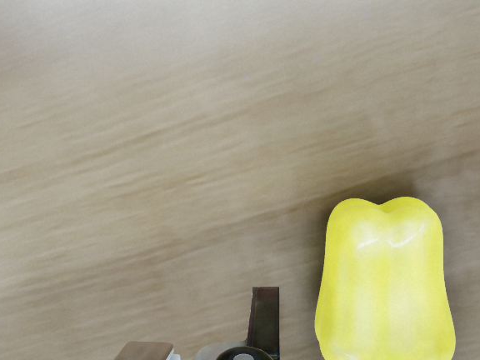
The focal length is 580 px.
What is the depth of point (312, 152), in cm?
21.2
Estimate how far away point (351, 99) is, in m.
0.207
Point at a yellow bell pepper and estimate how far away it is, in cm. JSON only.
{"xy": [377, 260], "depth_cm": 17.9}
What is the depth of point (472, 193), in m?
0.212
